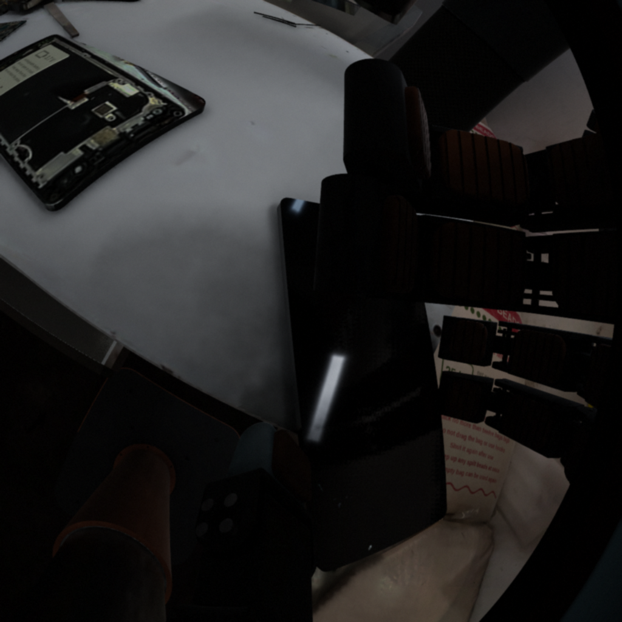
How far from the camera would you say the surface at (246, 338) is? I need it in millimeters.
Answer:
around 104 mm
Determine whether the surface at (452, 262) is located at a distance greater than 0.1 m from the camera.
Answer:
no
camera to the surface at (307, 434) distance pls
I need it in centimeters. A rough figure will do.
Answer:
around 10 cm
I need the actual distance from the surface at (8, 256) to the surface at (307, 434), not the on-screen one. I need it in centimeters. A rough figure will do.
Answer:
around 13 cm
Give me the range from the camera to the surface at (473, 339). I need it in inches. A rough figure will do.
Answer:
around 5 in
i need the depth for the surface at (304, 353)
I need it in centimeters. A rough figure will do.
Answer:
around 10 cm
